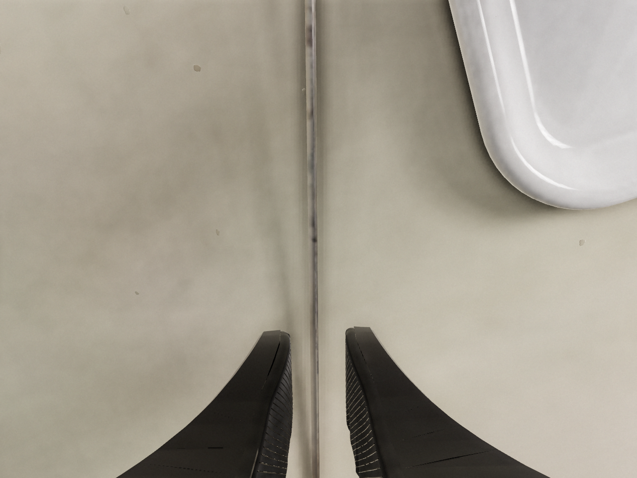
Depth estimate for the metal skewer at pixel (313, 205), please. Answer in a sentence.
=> The scene depth at the metal skewer at pixel (313, 205) is 13.4 cm.
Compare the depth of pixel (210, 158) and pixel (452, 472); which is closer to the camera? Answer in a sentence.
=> Between pixel (210, 158) and pixel (452, 472), the one more in the foreground is pixel (452, 472).
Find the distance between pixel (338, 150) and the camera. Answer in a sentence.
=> The scene depth at pixel (338, 150) is 13.8 cm.
